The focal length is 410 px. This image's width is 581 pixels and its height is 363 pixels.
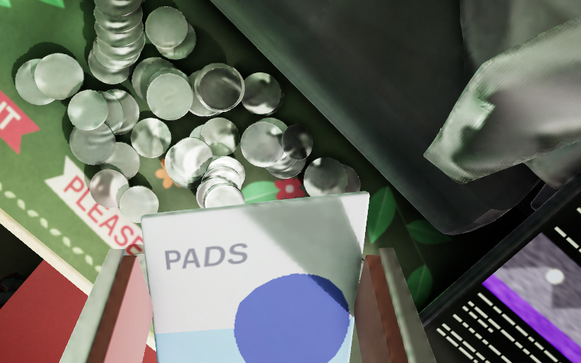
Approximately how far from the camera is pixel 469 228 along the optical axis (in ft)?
0.752

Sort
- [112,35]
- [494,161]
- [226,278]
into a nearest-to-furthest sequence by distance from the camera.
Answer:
[226,278] → [494,161] → [112,35]

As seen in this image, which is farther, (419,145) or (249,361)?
(419,145)

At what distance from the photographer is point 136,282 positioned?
3.65 inches

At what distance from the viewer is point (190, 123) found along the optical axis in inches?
8.92

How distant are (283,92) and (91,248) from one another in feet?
0.454

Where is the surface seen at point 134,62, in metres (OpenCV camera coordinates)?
(-0.086, -0.065, 0.219)

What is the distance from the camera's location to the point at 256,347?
10.9cm

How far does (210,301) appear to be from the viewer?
10.8 centimetres

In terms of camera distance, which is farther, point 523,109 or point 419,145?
point 419,145

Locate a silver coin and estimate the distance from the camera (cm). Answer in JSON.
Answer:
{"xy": [264, 151], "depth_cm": 22.4}

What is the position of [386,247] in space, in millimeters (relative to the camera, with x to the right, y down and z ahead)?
(55, 38, 242)

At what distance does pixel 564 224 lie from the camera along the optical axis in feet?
0.686

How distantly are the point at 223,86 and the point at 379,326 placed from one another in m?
0.159

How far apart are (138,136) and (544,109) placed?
0.185m

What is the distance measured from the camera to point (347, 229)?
108mm

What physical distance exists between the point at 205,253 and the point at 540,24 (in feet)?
0.566

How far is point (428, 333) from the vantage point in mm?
228
